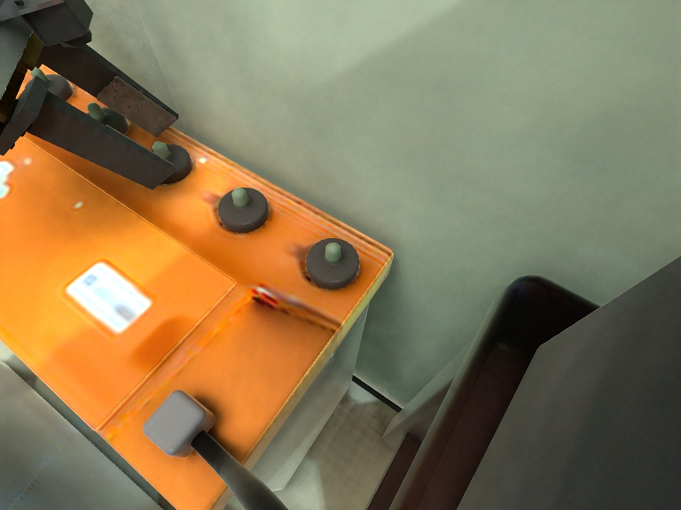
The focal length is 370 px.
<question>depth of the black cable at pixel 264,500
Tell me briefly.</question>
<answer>Roughly 105 millimeters.</answer>
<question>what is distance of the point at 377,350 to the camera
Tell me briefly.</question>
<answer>About 431 millimeters from the camera.</answer>
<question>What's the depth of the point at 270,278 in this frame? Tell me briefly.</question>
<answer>238 millimeters from the camera.</answer>
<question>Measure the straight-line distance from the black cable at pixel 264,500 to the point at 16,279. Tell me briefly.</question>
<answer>Close to 225 millimeters.</answer>
